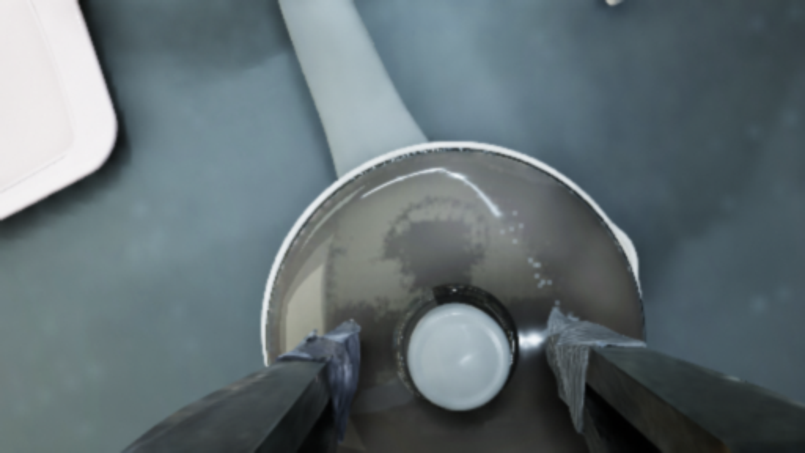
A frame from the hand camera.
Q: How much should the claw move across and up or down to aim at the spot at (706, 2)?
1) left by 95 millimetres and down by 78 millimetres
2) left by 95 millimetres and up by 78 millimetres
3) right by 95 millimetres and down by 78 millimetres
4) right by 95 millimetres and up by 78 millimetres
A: 4) right by 95 millimetres and up by 78 millimetres
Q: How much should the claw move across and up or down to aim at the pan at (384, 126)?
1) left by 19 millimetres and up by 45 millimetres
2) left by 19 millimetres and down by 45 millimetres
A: 1) left by 19 millimetres and up by 45 millimetres
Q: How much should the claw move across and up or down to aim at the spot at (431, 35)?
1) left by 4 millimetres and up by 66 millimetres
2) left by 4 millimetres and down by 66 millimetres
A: 1) left by 4 millimetres and up by 66 millimetres
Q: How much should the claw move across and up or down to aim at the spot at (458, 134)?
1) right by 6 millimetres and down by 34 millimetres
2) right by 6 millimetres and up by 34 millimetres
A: 2) right by 6 millimetres and up by 34 millimetres
